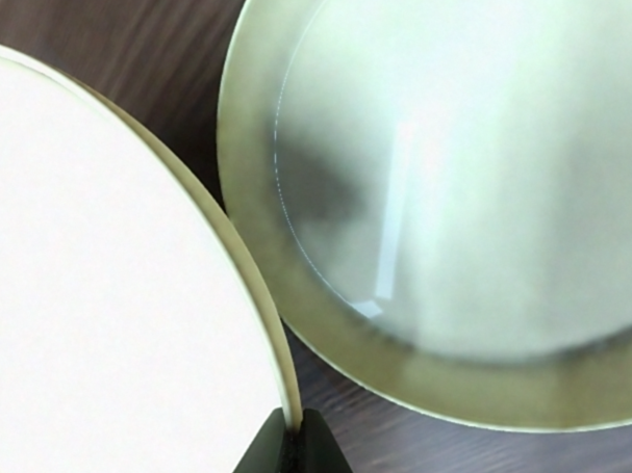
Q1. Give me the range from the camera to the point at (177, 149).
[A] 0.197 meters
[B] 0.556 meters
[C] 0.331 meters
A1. A

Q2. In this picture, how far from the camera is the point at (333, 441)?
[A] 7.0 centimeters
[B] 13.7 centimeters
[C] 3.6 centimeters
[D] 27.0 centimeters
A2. A

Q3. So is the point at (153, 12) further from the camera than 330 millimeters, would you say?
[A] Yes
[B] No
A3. B

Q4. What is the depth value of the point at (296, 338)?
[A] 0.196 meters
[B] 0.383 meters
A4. A

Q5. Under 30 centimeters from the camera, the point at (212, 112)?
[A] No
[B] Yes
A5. B

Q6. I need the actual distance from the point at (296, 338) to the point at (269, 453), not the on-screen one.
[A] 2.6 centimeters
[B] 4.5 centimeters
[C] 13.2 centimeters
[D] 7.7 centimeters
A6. C

